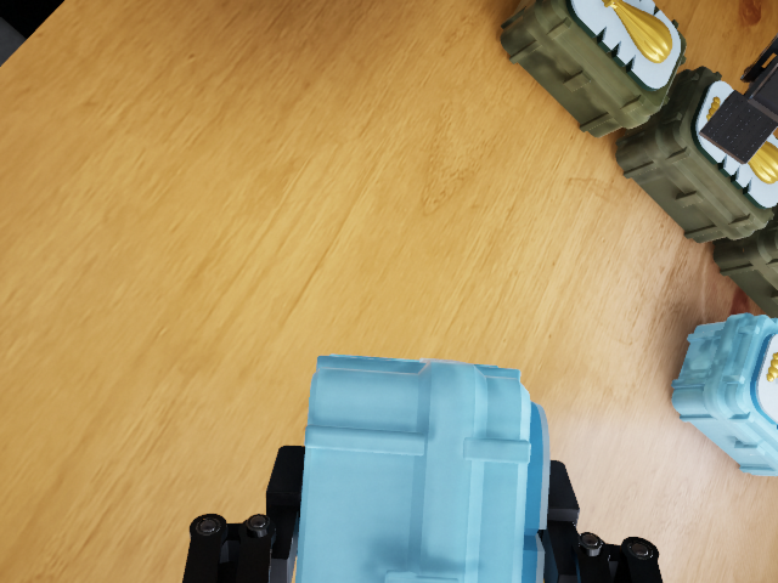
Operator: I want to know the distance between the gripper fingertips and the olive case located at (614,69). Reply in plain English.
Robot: The olive case located at (614,69) is 31.0 centimetres away.
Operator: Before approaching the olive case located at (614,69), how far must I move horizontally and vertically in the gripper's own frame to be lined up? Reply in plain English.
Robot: The sideways and vertical offset from the gripper's axis to the olive case located at (614,69) is 11.1 centimetres right and 5.2 centimetres up.
